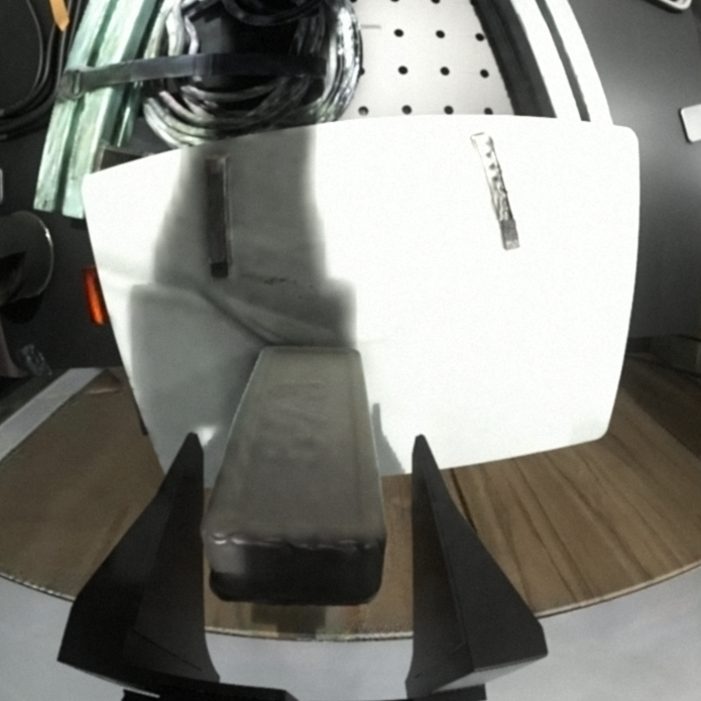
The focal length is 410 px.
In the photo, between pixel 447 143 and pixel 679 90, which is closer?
pixel 447 143

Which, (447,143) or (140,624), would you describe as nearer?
(140,624)

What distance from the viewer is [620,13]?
0.605 feet

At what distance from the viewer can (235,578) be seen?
0.098m

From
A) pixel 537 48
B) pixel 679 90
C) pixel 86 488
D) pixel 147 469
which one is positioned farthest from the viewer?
pixel 147 469

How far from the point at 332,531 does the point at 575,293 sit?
0.184 m

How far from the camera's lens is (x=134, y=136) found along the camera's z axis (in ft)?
0.665

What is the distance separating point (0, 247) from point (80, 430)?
2.507ft

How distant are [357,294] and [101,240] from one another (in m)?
0.137

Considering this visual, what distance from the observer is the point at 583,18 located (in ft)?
0.620

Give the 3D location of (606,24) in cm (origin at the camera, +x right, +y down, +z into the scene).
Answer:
(19.1, -23.4, 18.9)

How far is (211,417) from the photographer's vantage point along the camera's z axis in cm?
22.4

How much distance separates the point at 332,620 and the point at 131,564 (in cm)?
42.1

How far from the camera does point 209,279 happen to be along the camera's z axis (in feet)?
0.630

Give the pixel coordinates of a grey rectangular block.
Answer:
[286, 517]

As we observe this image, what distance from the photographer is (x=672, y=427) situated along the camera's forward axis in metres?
0.777

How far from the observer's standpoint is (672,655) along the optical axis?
0.288m

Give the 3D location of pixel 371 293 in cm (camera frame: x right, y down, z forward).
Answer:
(1.0, -2.8, 19.9)
